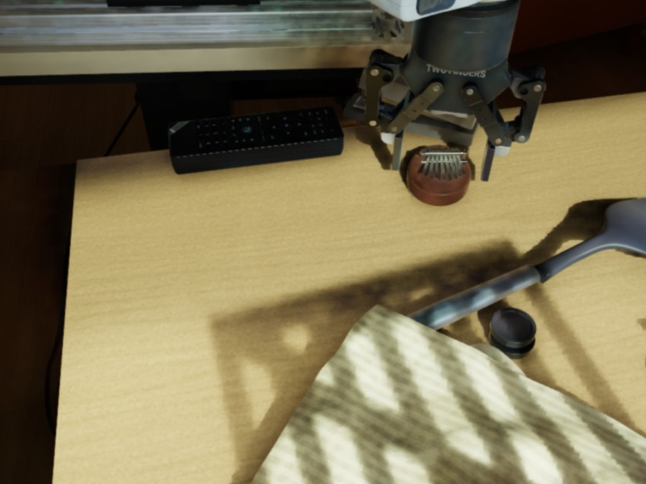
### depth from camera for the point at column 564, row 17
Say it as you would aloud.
one hundred ninety-one centimetres

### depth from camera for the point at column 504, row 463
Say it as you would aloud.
thirty-six centimetres

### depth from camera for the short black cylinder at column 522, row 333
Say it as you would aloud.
forty-six centimetres

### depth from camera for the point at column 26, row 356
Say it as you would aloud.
one hundred thirty-six centimetres

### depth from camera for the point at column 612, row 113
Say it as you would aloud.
sixty-eight centimetres

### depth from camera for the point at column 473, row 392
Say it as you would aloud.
forty-one centimetres

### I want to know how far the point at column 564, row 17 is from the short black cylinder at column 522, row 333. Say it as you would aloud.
one hundred seventy centimetres

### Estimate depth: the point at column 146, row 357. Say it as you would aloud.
forty-six centimetres

